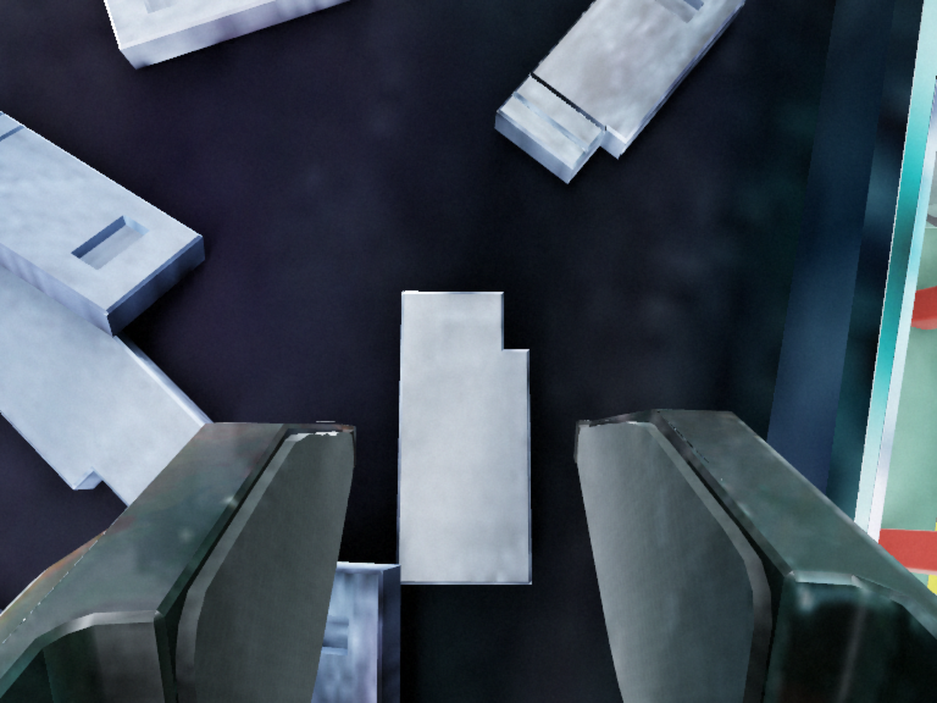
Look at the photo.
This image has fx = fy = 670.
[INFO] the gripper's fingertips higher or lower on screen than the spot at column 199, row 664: higher
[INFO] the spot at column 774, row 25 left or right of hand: right
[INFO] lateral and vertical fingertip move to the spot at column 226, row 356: 3.8 cm to the left, then 0.7 cm up
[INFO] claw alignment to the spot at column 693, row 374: 3.4 cm to the right, then 0.4 cm up
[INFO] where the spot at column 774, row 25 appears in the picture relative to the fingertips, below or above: above
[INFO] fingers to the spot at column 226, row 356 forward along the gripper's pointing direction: 1.7 cm
